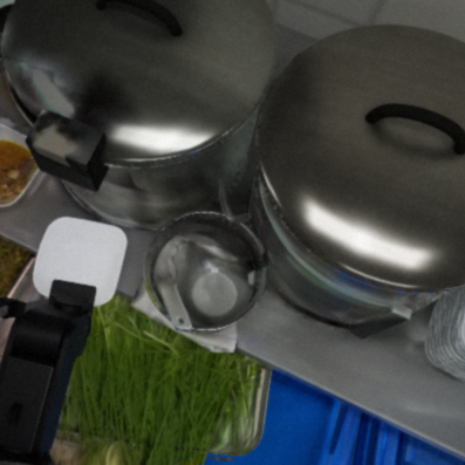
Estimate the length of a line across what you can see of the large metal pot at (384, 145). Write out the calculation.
Physical size ≈ 38.4 cm
Edge pixels: (308, 45), (460, 289)
Apparent size = sqrt((460 - 308)^2 + (289 - 45)^2) = 287 px
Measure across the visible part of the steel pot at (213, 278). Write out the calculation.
Physical size ≈ 20.1 cm
Edge pixels: (178, 215), (233, 325)
Apparent size = sqrt((233 - 178)^2 + (325 - 215)^2) = 123 px
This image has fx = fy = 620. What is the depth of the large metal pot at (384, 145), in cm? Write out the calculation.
Depth = focal length * physical size / apparent size = 620 * 38.4 / 287 = 83.0 cm
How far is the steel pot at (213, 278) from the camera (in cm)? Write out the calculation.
Depth = focal length * physical size / apparent size = 620 * 20.1 / 123 = 101.3 cm
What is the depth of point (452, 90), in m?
0.828
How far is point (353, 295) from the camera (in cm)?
87.0
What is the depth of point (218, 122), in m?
0.828
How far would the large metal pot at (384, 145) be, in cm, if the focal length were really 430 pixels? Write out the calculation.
Depth = focal length * physical size / apparent size = 430 * 38.4 / 287 = 57.5 cm
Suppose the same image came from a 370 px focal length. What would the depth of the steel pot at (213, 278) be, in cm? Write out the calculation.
Depth = focal length * physical size / apparent size = 370 * 20.1 / 123 = 60.5 cm
